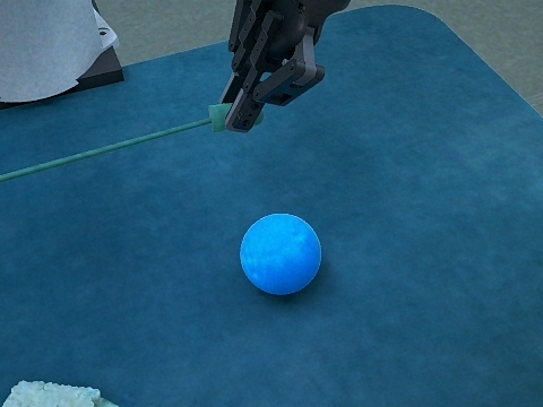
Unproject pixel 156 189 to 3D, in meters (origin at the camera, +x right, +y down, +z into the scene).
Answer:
(-0.104, -0.013, 0.694)

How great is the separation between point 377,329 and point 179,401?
158 mm

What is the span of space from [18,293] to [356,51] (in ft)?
1.441

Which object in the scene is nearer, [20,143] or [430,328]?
[430,328]

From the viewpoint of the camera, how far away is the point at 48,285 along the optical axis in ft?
2.038

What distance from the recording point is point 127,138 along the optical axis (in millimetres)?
744

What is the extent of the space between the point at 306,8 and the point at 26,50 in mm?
341

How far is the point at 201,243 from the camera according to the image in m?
0.647

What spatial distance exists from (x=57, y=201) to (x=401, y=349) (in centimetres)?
33.3

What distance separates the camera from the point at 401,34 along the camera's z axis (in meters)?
0.853

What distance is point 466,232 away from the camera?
646 mm

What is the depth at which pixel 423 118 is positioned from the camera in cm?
75.2

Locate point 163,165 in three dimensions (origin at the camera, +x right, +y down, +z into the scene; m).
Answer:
(-0.101, -0.036, 0.715)

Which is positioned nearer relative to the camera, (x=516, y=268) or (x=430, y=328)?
(x=430, y=328)

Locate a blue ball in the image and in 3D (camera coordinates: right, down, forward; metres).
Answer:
[281, 249], at (0.007, 0.034, 0.563)

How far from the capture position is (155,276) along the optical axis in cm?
62.4

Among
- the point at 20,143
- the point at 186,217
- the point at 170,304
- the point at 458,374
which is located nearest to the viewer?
the point at 458,374

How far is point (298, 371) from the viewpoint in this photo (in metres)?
0.558
